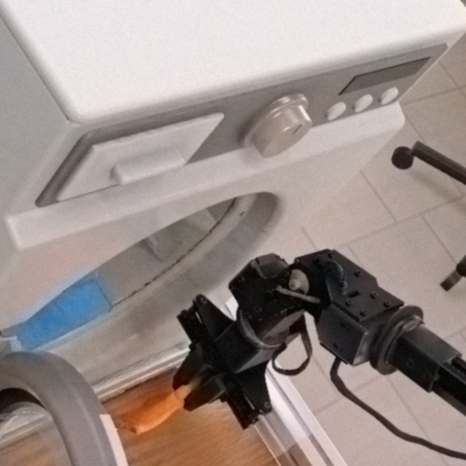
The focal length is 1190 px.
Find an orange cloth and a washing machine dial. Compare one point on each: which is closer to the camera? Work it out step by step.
Orange cloth: pixel (146, 421), depth ≈ 87.4 cm
Washing machine dial: pixel (281, 131), depth ≈ 73.1 cm
Depths: 73.1 < 87.4
Closer: washing machine dial
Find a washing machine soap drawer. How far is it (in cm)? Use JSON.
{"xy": [139, 160], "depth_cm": 66.3}
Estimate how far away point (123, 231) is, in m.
0.726
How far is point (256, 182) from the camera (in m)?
0.806
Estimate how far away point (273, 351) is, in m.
0.857
